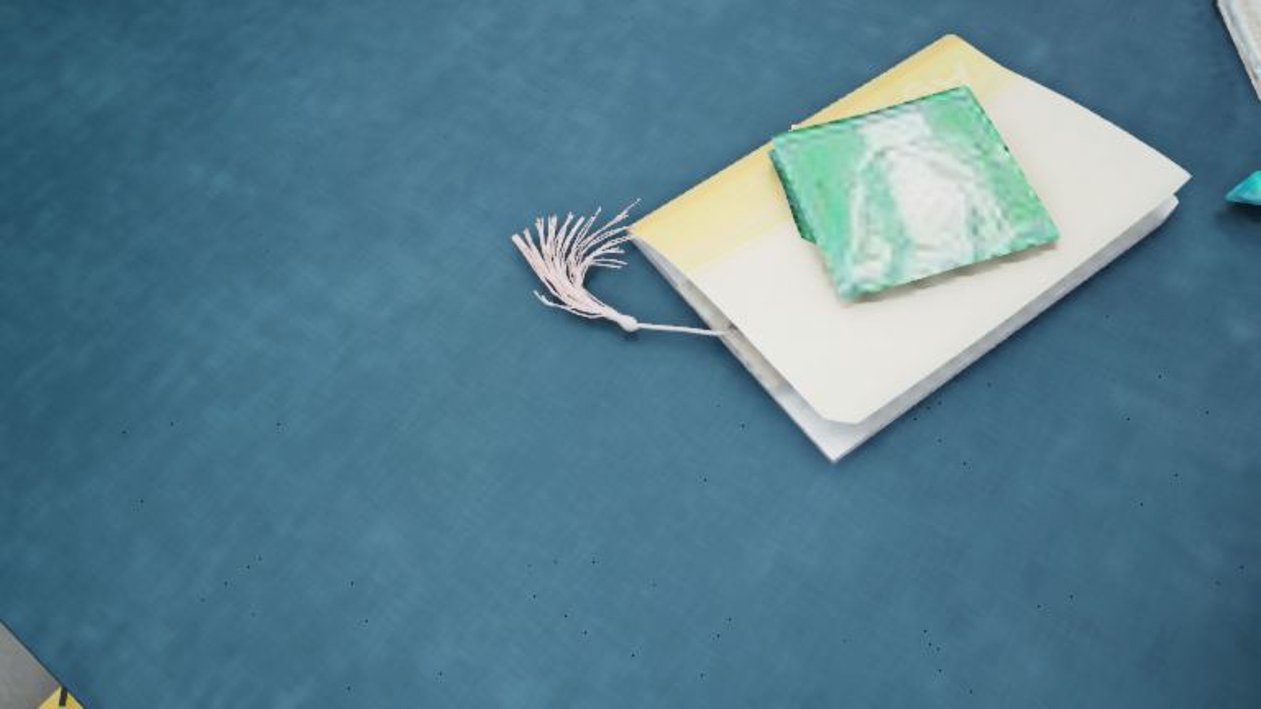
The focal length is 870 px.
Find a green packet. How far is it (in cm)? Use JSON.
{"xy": [856, 173], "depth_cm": 38.6}
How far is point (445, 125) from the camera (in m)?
0.465
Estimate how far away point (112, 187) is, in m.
0.462
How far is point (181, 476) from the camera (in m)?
0.375
